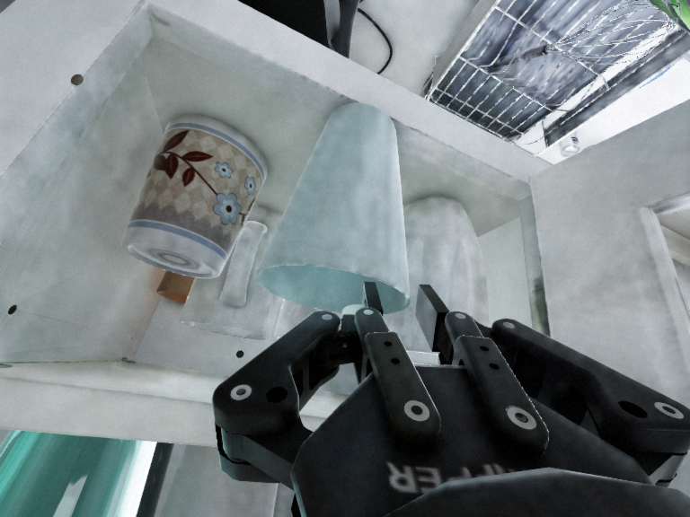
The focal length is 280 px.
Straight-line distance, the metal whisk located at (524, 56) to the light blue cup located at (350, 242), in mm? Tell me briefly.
Close to 631 millimetres.

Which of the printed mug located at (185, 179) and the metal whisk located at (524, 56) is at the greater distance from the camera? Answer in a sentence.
My answer is the metal whisk.

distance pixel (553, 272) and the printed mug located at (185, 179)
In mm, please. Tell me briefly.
Close to 266 millimetres.

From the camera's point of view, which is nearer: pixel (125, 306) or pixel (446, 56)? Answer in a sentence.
Pixel (125, 306) is nearer.

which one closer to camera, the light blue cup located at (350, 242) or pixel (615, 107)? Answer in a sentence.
The light blue cup located at (350, 242) is the nearer one.

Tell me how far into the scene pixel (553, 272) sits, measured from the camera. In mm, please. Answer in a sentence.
That's 186 millimetres.

